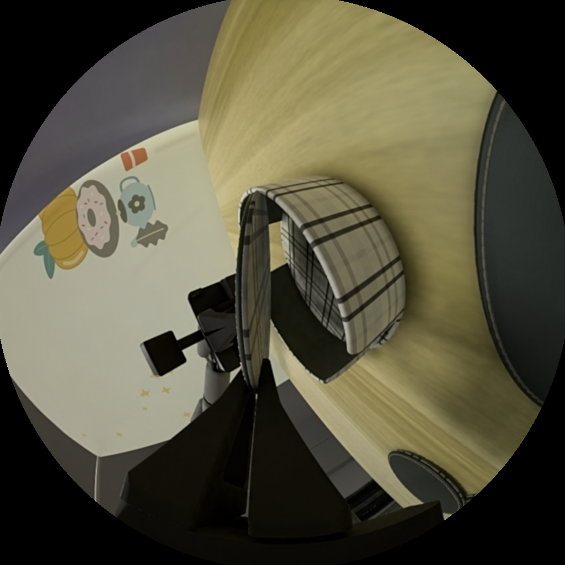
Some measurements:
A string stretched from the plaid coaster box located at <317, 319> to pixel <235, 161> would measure 19.0 centimetres.
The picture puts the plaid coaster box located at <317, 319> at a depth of 16.0 centimetres.
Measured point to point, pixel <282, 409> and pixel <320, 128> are 11.6 centimetres apart.
